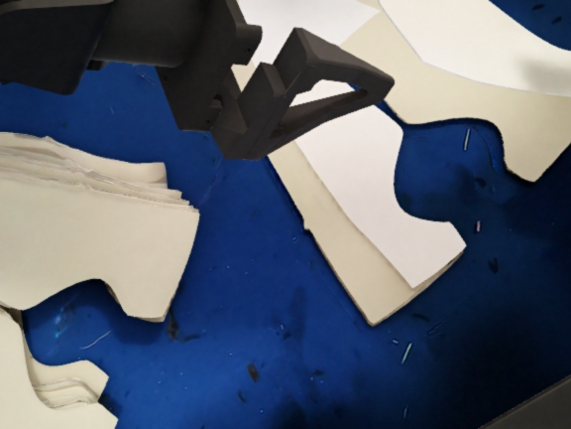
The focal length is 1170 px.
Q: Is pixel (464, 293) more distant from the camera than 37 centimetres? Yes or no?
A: Yes
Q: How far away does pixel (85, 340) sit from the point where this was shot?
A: 88.7 centimetres
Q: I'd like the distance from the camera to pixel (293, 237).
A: 89.8 centimetres
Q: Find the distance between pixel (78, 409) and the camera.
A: 85.2 centimetres
